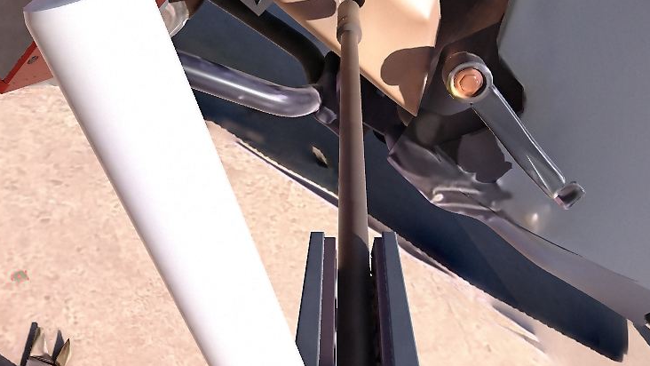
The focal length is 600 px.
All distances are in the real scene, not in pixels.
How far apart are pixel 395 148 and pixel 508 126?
97 millimetres

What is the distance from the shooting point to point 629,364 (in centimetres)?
75.8

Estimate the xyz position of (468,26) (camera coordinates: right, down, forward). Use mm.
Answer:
(99, -108, 406)

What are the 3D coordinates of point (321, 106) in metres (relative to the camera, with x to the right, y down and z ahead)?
(-0.002, -0.061, 0.476)

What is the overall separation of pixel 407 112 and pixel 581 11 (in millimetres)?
138

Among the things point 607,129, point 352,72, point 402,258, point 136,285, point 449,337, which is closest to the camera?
point 352,72

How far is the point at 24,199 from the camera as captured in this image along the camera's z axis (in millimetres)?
485

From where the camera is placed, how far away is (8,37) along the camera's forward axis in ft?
0.685

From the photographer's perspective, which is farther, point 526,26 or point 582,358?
point 582,358

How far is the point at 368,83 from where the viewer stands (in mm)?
442

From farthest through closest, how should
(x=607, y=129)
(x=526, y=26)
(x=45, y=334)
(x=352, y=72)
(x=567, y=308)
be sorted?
(x=567, y=308)
(x=45, y=334)
(x=607, y=129)
(x=526, y=26)
(x=352, y=72)

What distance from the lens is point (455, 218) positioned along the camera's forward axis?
2.561ft

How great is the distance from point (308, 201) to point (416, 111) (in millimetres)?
266

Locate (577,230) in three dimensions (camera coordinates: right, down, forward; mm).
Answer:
(186, 35, 435)

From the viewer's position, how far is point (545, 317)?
2.415ft

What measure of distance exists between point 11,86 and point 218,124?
1.452 ft

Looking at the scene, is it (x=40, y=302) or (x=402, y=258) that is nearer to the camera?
(x=40, y=302)

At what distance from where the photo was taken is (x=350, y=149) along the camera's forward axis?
8.01 inches

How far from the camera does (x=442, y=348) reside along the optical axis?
61.1 centimetres

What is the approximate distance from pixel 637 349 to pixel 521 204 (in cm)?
50.0

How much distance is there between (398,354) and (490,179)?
0.320 meters

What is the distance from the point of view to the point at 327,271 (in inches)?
5.57

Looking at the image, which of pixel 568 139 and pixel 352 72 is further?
pixel 568 139
